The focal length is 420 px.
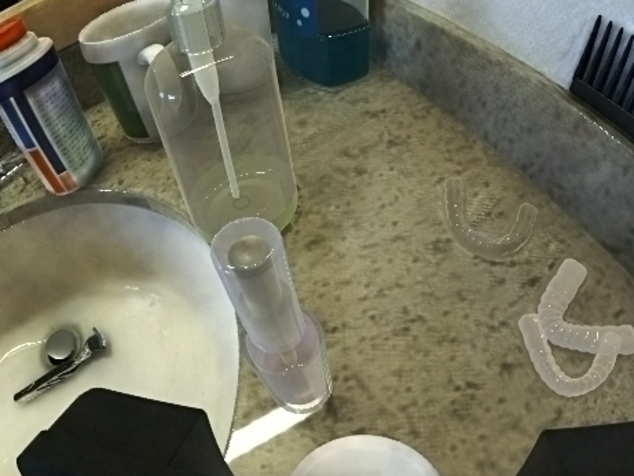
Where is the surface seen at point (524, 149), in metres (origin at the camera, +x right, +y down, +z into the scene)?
(0.154, -0.067, 0.283)

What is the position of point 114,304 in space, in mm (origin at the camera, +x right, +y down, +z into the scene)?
(-223, 72, 423)

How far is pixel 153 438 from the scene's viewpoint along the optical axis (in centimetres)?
4.3

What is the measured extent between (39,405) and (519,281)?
0.463 metres

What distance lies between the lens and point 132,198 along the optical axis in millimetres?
326

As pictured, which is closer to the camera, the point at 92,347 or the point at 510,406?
the point at 510,406

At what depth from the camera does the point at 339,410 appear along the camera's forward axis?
0.205 metres

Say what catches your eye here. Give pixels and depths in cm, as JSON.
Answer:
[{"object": "mouthwash bottle", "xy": [312, 26], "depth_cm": 33.6}, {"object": "red capped container", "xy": [62, 136], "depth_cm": 29.1}, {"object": "small translucent bottle", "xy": [303, 365], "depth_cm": 15.2}, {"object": "clear dental retainer", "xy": [625, 345], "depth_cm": 19.1}, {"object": "clear soap bottle", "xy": [217, 130], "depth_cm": 19.8}, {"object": "black comb", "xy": [618, 110], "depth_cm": 20.6}]

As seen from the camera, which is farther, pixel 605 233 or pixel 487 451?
pixel 605 233

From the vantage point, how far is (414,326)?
0.757ft

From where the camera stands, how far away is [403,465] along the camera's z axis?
7.4 centimetres

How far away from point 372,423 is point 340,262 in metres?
0.102

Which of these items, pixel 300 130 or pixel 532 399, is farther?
pixel 300 130

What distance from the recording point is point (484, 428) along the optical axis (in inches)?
7.49

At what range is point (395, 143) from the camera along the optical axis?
327mm

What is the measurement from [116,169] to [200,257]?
4.37 inches

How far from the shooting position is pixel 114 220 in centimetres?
36.0

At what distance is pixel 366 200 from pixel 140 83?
0.200 m
